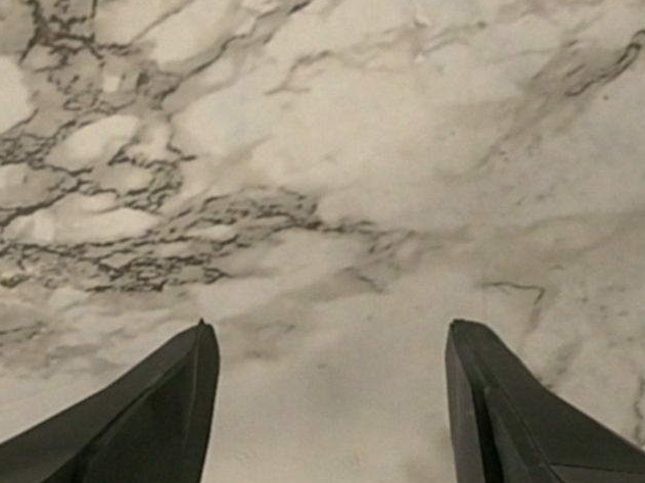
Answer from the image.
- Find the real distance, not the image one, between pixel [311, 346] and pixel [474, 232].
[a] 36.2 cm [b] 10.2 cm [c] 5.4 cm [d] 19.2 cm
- [c] 5.4 cm
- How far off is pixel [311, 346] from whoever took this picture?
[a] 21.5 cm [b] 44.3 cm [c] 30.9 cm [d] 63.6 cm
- [a] 21.5 cm
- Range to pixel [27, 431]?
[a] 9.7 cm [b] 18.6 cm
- [a] 9.7 cm
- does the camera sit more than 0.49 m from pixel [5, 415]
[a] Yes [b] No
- [b] No
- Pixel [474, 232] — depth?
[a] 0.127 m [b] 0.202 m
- [b] 0.202 m
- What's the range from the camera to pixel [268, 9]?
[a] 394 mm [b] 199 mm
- [b] 199 mm
